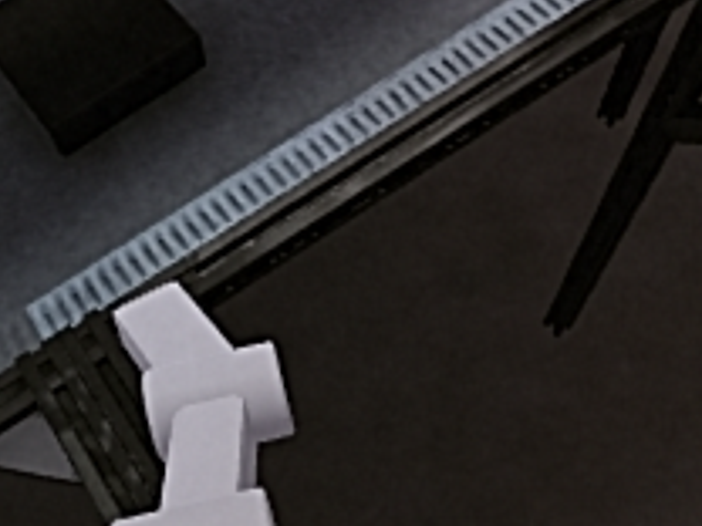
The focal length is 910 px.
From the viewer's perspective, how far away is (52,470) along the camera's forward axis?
512 millimetres

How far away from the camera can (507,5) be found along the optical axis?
2.172ft

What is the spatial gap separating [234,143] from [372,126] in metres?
0.093

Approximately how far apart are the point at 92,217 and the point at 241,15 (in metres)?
0.192

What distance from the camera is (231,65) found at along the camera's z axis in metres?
0.644

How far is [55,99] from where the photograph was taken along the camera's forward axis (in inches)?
23.16

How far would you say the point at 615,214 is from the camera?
1058 mm

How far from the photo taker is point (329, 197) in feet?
1.907

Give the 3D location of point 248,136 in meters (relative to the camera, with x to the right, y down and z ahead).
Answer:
(-0.072, -0.086, 0.617)

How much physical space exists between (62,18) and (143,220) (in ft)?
0.537

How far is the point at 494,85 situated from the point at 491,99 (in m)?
0.020

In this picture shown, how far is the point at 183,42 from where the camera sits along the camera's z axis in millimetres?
608

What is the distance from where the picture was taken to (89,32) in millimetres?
613

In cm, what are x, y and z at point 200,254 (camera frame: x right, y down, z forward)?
(-9.5, -0.5, 56.3)
